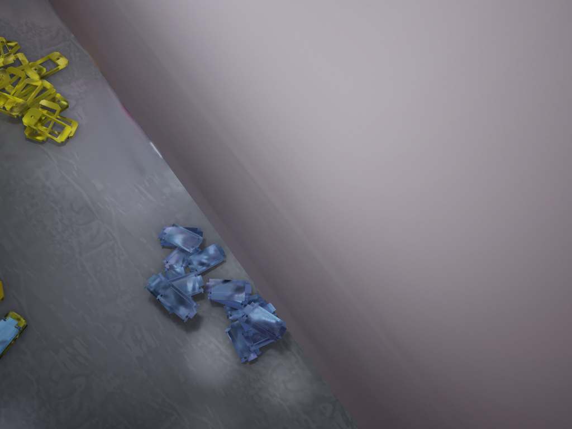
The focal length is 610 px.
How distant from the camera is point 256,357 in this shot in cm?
75.2

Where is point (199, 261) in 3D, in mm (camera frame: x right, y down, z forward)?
(-112, 61, 791)

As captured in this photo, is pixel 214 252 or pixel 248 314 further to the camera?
pixel 214 252

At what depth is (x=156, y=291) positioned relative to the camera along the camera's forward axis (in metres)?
0.75

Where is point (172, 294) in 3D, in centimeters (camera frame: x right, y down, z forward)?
(-13.7, 9.7, 74.2)

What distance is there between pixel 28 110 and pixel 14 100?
0.02 metres

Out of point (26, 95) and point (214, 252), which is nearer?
point (214, 252)

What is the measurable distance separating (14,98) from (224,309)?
16.35 inches

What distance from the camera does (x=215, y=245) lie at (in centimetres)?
80.8

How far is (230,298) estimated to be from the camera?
76.6cm

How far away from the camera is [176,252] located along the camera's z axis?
31.40 inches

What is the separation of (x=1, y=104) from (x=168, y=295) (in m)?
0.38

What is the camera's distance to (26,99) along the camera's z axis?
2.870ft

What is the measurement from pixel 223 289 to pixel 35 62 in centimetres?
44.5

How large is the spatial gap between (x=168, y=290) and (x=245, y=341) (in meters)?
0.11

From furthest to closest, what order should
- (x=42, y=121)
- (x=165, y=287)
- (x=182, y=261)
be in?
(x=42, y=121)
(x=182, y=261)
(x=165, y=287)

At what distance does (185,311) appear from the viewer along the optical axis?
29.14 inches

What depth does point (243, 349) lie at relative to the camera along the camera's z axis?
2.470 feet

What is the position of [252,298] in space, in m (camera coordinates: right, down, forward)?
(-0.043, 0.108, 0.787)

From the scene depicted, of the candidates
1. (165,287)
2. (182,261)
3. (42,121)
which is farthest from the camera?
(42,121)

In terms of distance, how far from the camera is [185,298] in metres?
0.74

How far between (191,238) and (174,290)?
7.7 cm

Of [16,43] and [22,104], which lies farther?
[16,43]
